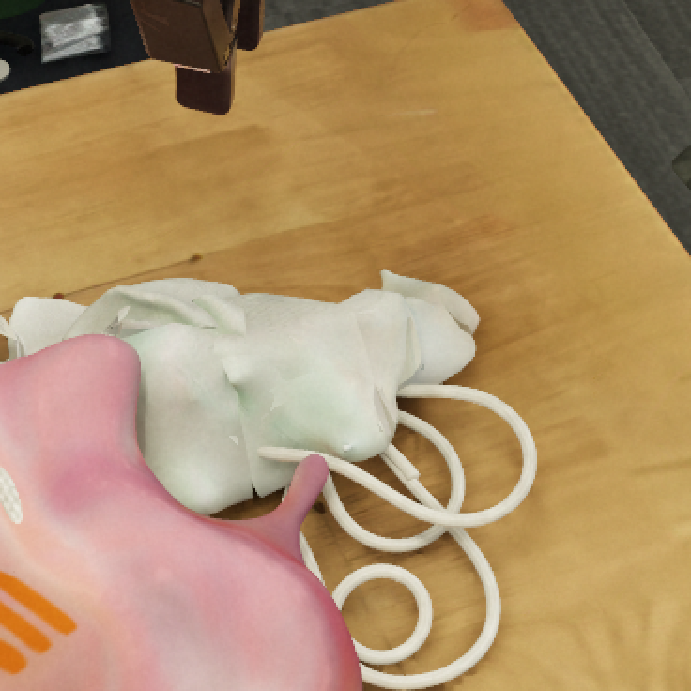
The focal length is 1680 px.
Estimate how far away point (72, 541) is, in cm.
61.0
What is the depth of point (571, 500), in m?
0.727
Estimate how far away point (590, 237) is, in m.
0.831
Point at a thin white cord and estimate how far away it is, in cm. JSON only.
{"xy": [511, 500], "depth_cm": 67.8}
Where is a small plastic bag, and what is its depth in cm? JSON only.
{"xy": [89, 34], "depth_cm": 105.6}
